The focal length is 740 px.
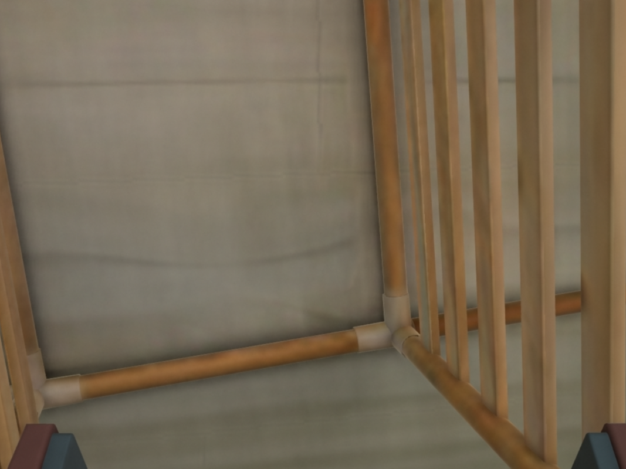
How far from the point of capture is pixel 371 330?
556 millimetres

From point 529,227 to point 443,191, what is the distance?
106 millimetres

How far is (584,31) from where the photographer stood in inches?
10.85

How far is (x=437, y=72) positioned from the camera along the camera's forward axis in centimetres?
42.4

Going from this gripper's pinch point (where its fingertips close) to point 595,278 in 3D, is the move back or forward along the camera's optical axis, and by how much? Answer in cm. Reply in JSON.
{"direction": "forward", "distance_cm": 16.0}

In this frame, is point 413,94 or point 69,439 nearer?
point 69,439

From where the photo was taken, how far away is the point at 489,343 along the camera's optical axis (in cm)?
40.0

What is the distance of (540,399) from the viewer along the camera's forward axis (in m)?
0.349

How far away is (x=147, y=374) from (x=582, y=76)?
0.367 meters

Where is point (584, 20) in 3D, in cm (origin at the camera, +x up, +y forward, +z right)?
(7.9, 27.5, 10.1)

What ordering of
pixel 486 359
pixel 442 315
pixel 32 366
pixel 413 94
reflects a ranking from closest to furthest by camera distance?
1. pixel 486 359
2. pixel 413 94
3. pixel 32 366
4. pixel 442 315

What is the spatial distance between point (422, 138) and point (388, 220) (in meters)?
0.086

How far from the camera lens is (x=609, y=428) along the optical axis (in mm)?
112

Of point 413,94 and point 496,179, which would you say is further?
point 413,94

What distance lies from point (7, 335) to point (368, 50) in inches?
11.76

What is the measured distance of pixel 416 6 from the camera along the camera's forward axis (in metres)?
0.455

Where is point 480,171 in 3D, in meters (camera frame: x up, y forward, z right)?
(0.033, 0.383, 0.086)

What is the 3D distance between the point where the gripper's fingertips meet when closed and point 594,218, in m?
0.190

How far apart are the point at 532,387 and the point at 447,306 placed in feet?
0.351

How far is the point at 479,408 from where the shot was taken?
416 mm

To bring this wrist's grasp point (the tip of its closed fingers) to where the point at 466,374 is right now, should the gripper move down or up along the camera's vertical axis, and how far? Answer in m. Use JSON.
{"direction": "down", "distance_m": 0.057}

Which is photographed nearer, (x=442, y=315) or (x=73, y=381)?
(x=73, y=381)

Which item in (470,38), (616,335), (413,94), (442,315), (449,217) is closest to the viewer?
(616,335)

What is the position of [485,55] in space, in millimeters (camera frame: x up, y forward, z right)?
(87, 361, 84)

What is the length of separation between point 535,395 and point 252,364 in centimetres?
24.1

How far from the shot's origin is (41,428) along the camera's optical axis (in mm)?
113

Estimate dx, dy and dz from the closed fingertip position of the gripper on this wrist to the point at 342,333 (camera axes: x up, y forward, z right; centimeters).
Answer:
(-4.6, 42.6, 2.0)
